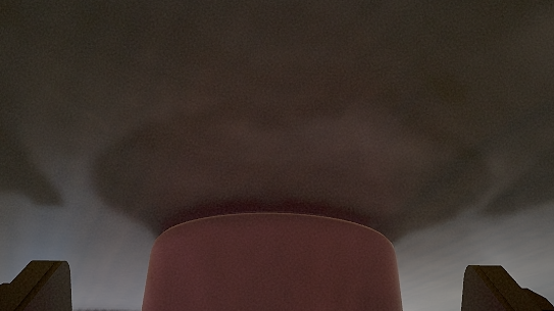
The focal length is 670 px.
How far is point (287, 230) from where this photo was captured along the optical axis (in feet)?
0.438

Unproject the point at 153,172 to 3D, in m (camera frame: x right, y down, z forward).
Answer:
(-0.022, 0.003, 0.121)

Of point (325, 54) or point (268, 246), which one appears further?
point (268, 246)

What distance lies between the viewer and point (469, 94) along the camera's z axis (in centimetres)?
9.1

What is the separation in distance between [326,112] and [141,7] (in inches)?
1.33

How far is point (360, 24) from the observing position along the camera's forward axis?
0.250 ft

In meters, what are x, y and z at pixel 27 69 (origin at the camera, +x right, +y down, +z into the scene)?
(-0.032, -0.011, 0.087)

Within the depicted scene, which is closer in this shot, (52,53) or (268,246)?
(52,53)

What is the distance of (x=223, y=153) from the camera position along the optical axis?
0.369 feet

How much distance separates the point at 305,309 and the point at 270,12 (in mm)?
70

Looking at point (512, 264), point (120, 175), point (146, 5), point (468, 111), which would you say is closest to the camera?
point (146, 5)

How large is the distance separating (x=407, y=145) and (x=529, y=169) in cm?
2.5

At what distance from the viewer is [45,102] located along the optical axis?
9.6cm

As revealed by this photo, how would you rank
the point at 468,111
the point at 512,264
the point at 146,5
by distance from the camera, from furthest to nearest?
1. the point at 512,264
2. the point at 468,111
3. the point at 146,5

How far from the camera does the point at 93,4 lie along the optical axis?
0.242 ft

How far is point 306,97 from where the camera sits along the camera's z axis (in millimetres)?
93

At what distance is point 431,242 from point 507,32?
93 mm

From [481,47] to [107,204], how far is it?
0.285 ft

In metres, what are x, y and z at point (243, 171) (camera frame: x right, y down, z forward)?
(-0.006, 0.003, 0.120)

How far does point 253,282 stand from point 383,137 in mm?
42

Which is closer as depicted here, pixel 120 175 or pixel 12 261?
pixel 120 175

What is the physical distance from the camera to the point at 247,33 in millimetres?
78

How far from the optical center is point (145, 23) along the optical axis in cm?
7.7
